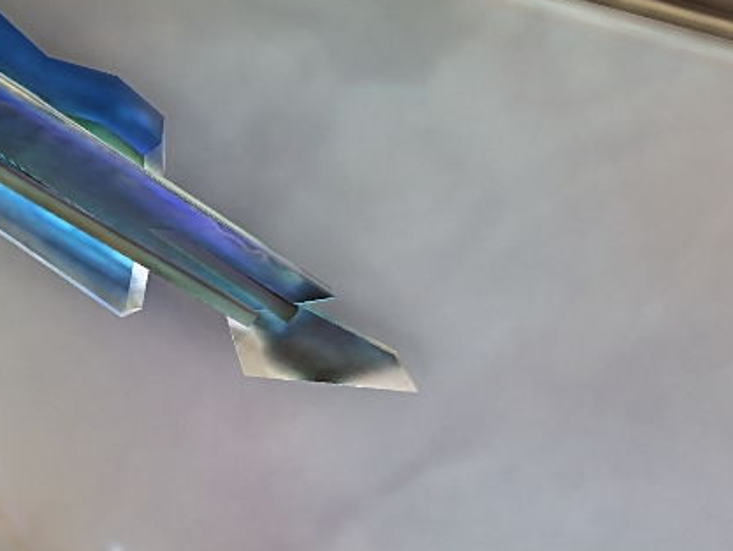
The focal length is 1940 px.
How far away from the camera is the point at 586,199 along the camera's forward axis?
30.8cm

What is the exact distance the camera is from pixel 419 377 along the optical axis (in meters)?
0.32

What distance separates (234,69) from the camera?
0.983ft

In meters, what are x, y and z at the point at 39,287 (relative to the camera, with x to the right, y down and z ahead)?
(-0.054, 0.002, 0.318)

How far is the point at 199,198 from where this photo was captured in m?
0.31

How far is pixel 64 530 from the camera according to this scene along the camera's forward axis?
0.34 metres

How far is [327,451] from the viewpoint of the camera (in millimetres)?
331

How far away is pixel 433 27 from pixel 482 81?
0.038ft

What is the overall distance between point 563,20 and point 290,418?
0.08 metres

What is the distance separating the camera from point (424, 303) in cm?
31.8

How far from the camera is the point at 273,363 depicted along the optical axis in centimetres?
31.7

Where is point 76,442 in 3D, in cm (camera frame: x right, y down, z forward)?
(-5.0, 2.9, 33.2)

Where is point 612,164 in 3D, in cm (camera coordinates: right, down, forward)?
(3.9, -1.7, 30.5)

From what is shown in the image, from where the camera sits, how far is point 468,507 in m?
0.34

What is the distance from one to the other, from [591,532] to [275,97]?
97 millimetres
